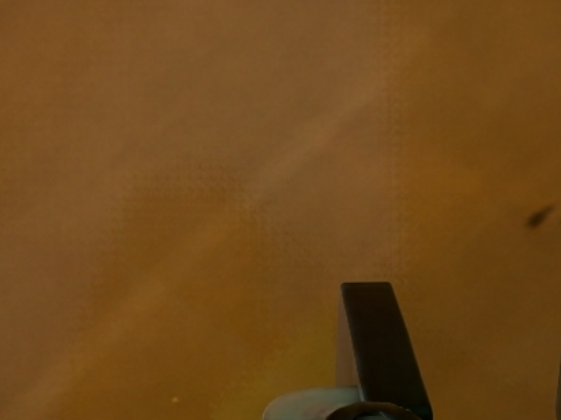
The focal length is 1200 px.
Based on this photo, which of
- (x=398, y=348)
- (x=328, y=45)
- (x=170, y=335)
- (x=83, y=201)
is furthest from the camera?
(x=170, y=335)

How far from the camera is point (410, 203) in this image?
274mm

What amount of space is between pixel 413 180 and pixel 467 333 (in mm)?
53

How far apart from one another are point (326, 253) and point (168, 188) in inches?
1.64

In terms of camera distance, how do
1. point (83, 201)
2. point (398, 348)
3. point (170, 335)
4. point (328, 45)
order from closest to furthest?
point (398, 348)
point (328, 45)
point (83, 201)
point (170, 335)

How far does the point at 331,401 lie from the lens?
139 millimetres

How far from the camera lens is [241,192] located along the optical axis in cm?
27.1

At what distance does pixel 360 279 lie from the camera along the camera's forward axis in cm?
28.9

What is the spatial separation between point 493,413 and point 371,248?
0.071m

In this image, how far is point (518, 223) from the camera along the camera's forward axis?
0.279m

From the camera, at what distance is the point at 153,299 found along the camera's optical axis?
292 mm

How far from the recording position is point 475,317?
0.299 m

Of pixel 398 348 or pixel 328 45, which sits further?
pixel 328 45

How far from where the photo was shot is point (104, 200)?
27.1 cm

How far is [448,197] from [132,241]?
74 millimetres

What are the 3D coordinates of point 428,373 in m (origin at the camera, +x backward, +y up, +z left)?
(-0.311, -0.042, -0.038)

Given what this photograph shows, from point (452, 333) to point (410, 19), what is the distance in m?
0.093

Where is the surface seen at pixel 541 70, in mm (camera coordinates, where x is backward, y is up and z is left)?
(-252, 29, -55)

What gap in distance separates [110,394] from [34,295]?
0.130 feet

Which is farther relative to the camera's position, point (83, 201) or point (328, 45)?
point (83, 201)

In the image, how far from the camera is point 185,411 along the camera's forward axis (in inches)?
12.56

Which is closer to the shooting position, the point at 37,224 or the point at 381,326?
the point at 381,326

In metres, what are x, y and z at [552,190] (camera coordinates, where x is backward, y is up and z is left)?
(-0.273, 0.004, -0.062)
